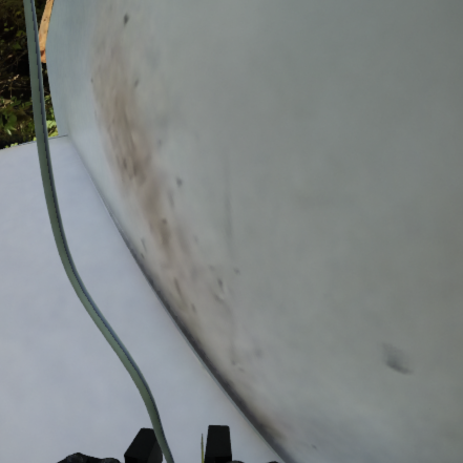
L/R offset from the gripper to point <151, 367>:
3.7 cm to the left
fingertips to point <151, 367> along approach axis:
9.3 cm
